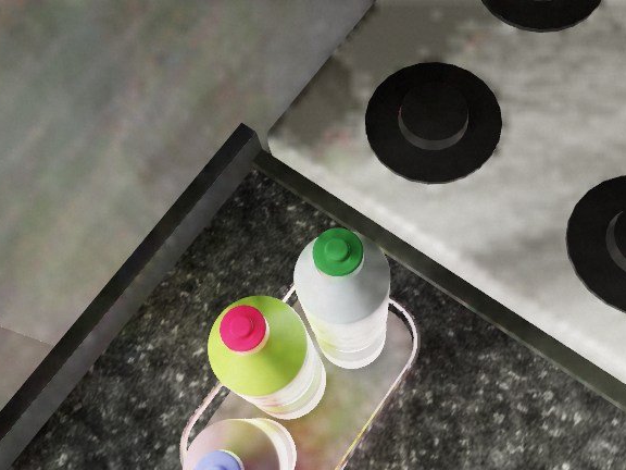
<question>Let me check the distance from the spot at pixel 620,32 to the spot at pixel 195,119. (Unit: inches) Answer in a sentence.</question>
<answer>From the spot at pixel 620,32 to the spot at pixel 195,119 it is 19.3 in.</answer>
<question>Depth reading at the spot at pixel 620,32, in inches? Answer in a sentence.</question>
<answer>From the viewpoint of this photo, the spot at pixel 620,32 is 28.9 in away.</answer>
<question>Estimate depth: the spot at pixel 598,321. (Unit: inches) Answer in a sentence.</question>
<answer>In camera coordinates, the spot at pixel 598,321 has a depth of 24.9 in.</answer>
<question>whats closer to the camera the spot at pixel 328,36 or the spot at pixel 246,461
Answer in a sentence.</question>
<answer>Looking at the spot at pixel 328,36 and the spot at pixel 246,461, the camera sits closer to the spot at pixel 246,461.</answer>
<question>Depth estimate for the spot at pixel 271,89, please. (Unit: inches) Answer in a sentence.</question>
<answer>The estimated depth of the spot at pixel 271,89 from the camera is 28.5 in.</answer>
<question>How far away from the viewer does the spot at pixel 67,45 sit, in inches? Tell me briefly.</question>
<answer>The depth of the spot at pixel 67,45 is 17.4 in.</answer>
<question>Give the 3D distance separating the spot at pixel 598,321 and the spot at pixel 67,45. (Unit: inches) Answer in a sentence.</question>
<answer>A string stretched from the spot at pixel 598,321 to the spot at pixel 67,45 would measure 20.8 in.</answer>
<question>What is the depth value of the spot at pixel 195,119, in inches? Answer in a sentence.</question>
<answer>The distance from the camera to the spot at pixel 195,119 is 24.7 in.</answer>
